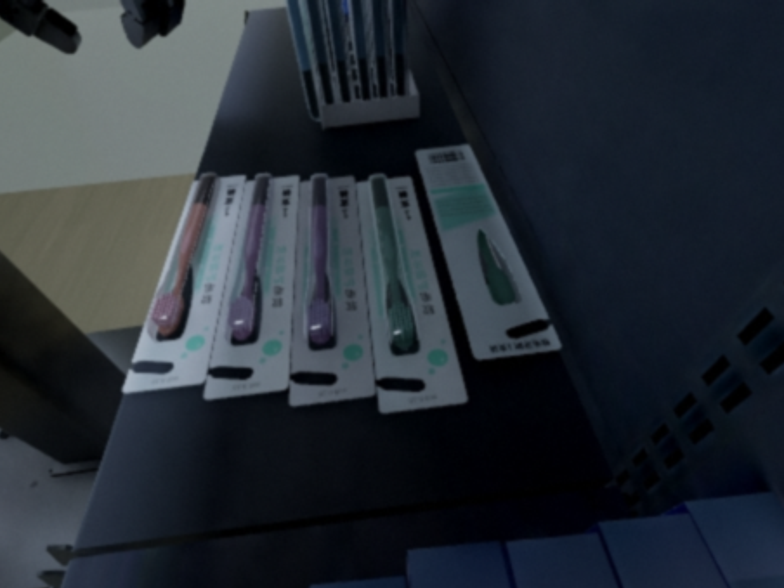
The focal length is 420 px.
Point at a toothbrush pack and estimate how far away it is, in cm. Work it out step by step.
Pixel: (406, 261)
Edges: (368, 295), (438, 286)
Apparent size = √((438 − 368)² + (295 − 286)²) = 71 px
Real size ≈ 5.1 cm
Depth = focal length × real size / apparent size = 420 × 5.1 / 71 = 30.2 cm
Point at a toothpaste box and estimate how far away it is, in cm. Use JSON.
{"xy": [753, 540], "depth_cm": 12.8}
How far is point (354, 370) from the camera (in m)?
0.27
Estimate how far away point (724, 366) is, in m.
0.15
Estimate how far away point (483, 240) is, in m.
0.32
